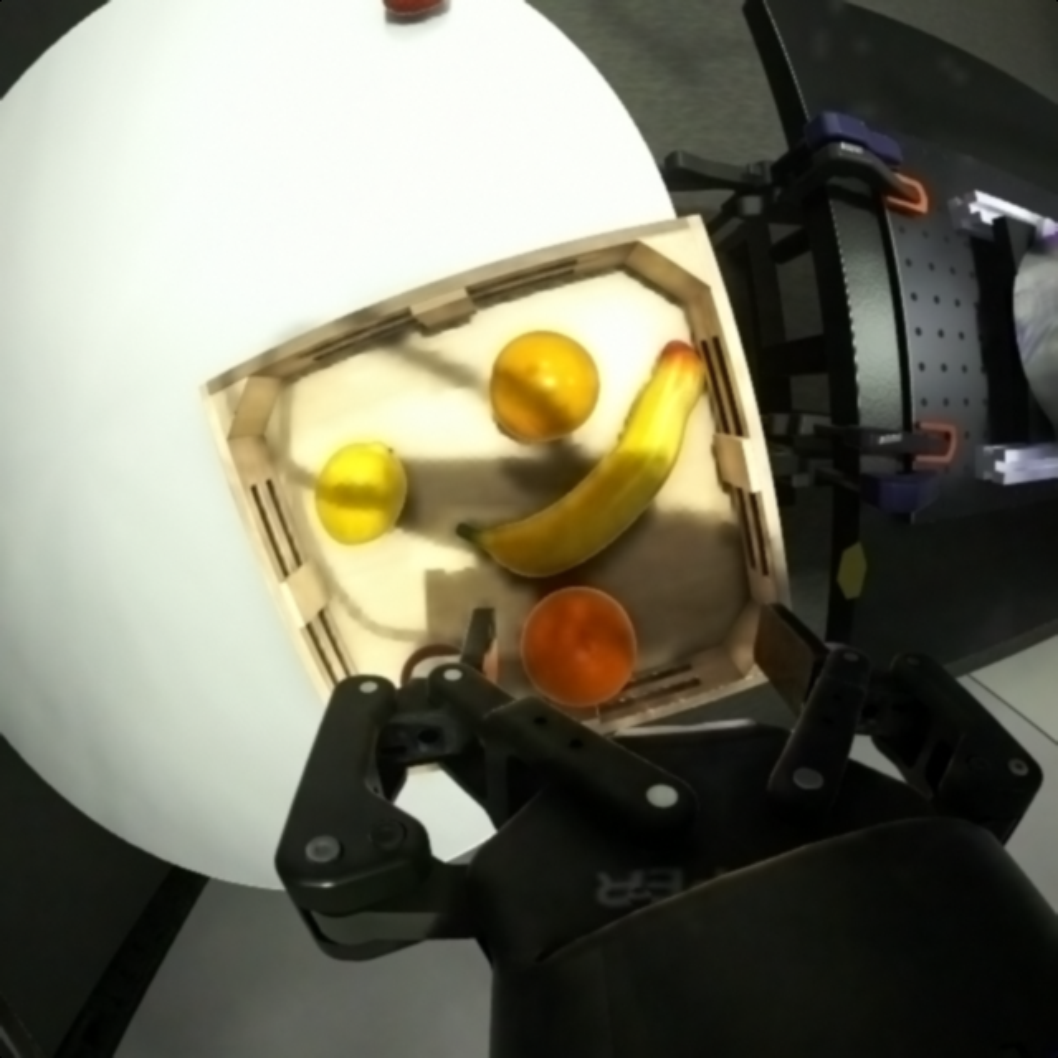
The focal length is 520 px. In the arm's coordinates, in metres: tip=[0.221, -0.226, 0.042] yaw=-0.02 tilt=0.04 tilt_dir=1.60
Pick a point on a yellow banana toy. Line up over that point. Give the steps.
Yellow banana toy: pixel (638, 468)
Going straight down, the gripper lands at: (588, 529)
Error right in the picture: about 0.028 m
Error up in the picture: about 0.034 m
Picture right, in the arm's axes = (cos(yaw), sin(yaw)) = (cos(-0.02), sin(-0.02)) = (1.000, -0.020)
Picture up, in the arm's axes = (-sin(yaw), cos(yaw)) = (0.020, 1.000)
Move = error right * picture right + error up * picture up = 0.028 * (1.000, -0.020) + 0.034 * (0.020, 1.000) = (0.029, 0.033) m
Goal = tip + move = (0.221, -0.226) + (0.029, 0.033) = (0.250, -0.193) m
Length of the move = sqrt(0.029^2 + 0.033^2) = 0.044 m
Lined up already (within 0.02 m)? 0.044 >= 0.02, so no
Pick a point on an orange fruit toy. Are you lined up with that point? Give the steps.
Orange fruit toy: pixel (557, 655)
Going straight down, the gripper lands at: (588, 529)
Error right in the picture: about -0.017 m
Error up in the picture: about -0.064 m
Picture right, in the arm's axes = (cos(yaw), sin(yaw)) = (cos(-0.02), sin(-0.02)) = (1.000, -0.020)
Picture up, in the arm's axes = (-sin(yaw), cos(yaw)) = (0.020, 1.000)
Move = error right * picture right + error up * picture up = -0.017 * (1.000, -0.020) + (-0.064) * (0.020, 1.000) = (-0.018, -0.064) m
Goal = tip + move = (0.221, -0.226) + (-0.018, -0.064) = (0.203, -0.290) m
Length of the move = sqrt((-0.018)^2 + (-0.064)^2) = 0.066 m
Lined up (within 0.02 m)? 0.066 >= 0.02, so no
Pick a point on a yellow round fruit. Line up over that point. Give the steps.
Yellow round fruit: pixel (559, 379)
Going straight down, the gripper lands at: (588, 529)
Error right in the picture: about -0.018 m
Error up in the picture: about 0.081 m
Picture right, in the arm's axes = (cos(yaw), sin(yaw)) = (cos(-0.02), sin(-0.02)) = (1.000, -0.020)
Picture up, in the arm's axes = (-sin(yaw), cos(yaw)) = (0.020, 1.000)
Move = error right * picture right + error up * picture up = -0.018 * (1.000, -0.020) + 0.081 * (0.020, 1.000) = (-0.016, 0.081) m
Goal = tip + move = (0.221, -0.226) + (-0.016, 0.081) = (0.205, -0.145) m
Length of the move = sqrt((-0.016)^2 + 0.081^2) = 0.083 m
Lined up already (within 0.02 m)? 0.083 >= 0.02, so no
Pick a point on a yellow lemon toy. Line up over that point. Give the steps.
Yellow lemon toy: pixel (354, 508)
Going straight down, the gripper lands at: (588, 529)
Error right in the picture: about -0.127 m
Error up in the picture: about 0.014 m
Picture right, in the arm's axes = (cos(yaw), sin(yaw)) = (cos(-0.02), sin(-0.02)) = (1.000, -0.020)
Picture up, in the arm's axes = (-sin(yaw), cos(yaw)) = (0.020, 1.000)
Move = error right * picture right + error up * picture up = -0.127 * (1.000, -0.020) + 0.014 * (0.020, 1.000) = (-0.127, 0.017) m
Goal = tip + move = (0.221, -0.226) + (-0.127, 0.017) = (0.094, -0.209) m
Length of the move = sqrt((-0.127)^2 + 0.017^2) = 0.128 m
Lined up already (within 0.02 m)? 0.128 >= 0.02, so no
